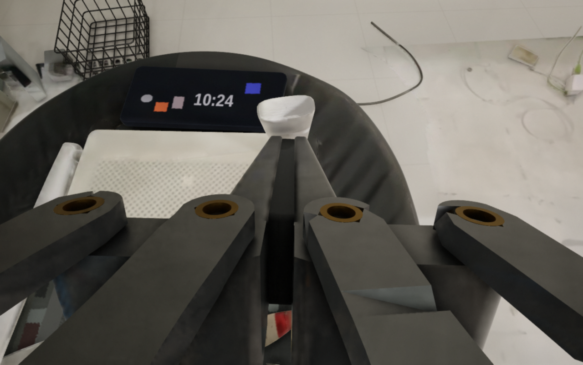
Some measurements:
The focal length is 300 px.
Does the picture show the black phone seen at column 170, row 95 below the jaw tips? no
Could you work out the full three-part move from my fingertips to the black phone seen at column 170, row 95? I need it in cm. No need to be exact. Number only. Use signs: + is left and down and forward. +12, -1, +19
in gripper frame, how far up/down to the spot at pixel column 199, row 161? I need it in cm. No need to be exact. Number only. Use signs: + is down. +3
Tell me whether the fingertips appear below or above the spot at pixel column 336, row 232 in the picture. above
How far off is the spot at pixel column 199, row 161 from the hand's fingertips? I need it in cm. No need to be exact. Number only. 14
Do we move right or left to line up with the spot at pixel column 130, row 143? left
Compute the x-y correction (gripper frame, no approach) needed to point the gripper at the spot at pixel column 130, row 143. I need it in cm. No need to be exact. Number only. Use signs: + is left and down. +13, +2
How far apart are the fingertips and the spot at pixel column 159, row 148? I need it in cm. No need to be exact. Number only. 16
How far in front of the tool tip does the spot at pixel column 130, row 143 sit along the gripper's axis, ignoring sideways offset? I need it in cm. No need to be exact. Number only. 13
